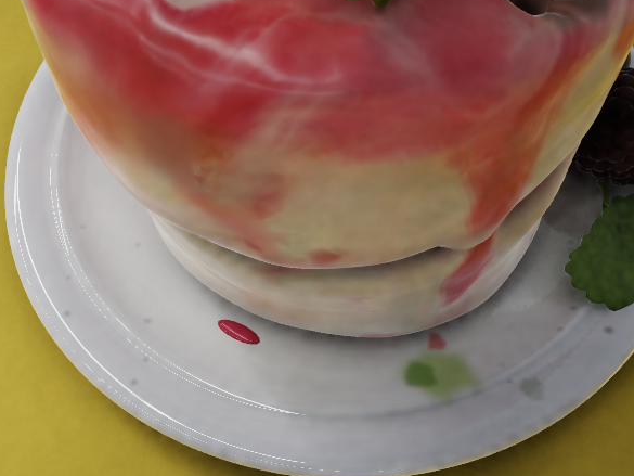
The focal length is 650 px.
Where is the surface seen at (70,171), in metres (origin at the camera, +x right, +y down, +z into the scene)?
(-0.046, -0.012, 0.120)

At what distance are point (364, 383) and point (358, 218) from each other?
1.62 inches

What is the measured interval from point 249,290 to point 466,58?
48 mm

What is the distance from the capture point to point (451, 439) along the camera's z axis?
95 millimetres

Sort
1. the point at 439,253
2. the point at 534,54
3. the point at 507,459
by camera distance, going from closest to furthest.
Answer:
the point at 534,54 < the point at 439,253 < the point at 507,459

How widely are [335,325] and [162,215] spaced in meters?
0.034

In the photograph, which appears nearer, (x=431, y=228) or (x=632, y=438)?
(x=431, y=228)

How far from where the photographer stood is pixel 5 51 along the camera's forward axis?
14.9 centimetres

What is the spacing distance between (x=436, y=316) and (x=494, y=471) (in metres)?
0.028

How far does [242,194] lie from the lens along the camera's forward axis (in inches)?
2.67

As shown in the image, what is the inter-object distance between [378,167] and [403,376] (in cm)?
4.8

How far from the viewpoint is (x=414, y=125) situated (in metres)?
0.061

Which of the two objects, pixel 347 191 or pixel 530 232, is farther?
pixel 530 232

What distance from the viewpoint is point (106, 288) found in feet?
0.356

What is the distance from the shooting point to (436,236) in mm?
76

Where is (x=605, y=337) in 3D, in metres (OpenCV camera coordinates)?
(0.045, 0.016, 0.103)

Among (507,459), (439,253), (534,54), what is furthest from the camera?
(507,459)

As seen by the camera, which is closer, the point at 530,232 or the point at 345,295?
the point at 345,295

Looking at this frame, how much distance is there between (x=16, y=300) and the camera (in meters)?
0.119

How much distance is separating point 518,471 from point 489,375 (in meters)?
0.018

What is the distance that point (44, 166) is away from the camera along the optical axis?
0.119 m

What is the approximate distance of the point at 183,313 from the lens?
0.108 metres

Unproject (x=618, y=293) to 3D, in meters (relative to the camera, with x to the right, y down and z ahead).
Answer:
(0.048, 0.009, 0.105)
